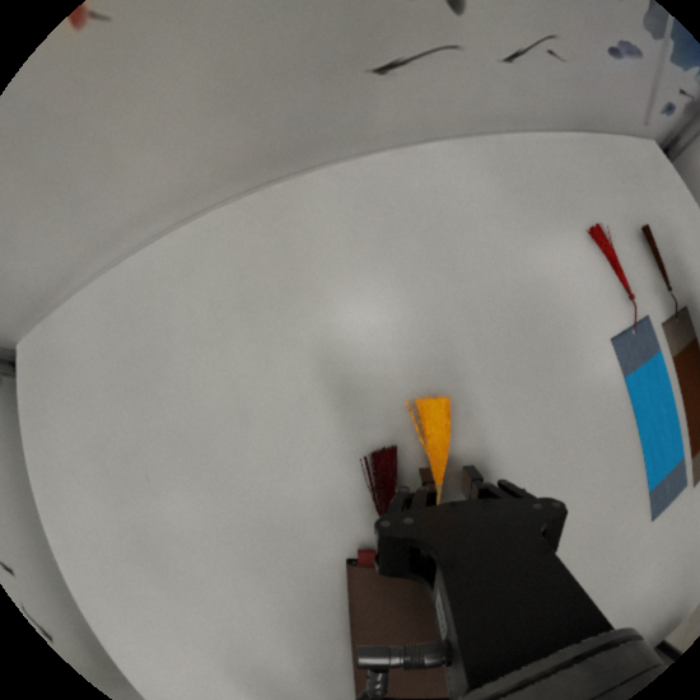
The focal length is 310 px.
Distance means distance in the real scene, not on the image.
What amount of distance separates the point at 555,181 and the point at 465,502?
0.319 meters

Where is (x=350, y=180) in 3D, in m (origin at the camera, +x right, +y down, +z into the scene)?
(-0.001, -0.158, 0.255)

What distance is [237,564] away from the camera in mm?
207

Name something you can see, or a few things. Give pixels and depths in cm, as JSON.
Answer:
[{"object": "red bookmark", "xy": [383, 469], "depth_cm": 20.6}]

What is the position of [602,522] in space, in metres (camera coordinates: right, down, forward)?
(0.226, 0.162, 0.178)

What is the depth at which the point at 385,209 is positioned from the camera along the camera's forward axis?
0.246m

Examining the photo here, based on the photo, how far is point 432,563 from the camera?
100mm

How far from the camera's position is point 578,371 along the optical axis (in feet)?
0.675

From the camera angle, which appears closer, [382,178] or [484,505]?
[484,505]

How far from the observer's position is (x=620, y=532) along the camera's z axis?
17.2 cm

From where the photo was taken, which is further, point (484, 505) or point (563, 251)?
point (563, 251)

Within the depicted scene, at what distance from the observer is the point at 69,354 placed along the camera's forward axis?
26.1 centimetres

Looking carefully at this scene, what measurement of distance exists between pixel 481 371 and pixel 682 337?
10.58 inches

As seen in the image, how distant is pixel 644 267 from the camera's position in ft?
0.691

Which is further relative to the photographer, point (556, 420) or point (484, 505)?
point (556, 420)

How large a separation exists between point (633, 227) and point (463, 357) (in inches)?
10.83

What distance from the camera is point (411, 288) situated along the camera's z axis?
0.231 m

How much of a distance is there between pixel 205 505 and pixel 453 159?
1.293ft
